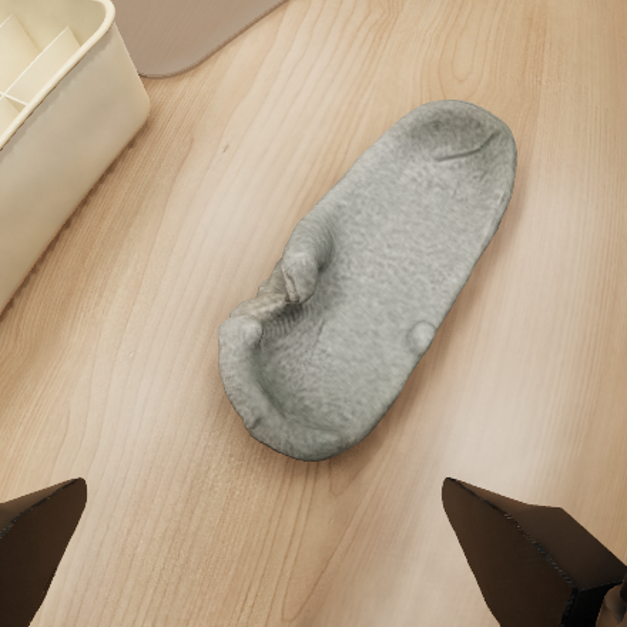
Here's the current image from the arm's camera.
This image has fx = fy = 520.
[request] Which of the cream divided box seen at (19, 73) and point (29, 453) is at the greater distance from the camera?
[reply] The cream divided box seen at (19, 73) is the more distant one.
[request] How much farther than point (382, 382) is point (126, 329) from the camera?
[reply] Around 0.035 metres deeper.
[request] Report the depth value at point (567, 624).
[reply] Depth: 0.062 metres.
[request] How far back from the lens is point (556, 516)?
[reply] I'd estimate 0.084 metres.
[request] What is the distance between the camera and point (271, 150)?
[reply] Looks like 0.257 metres.
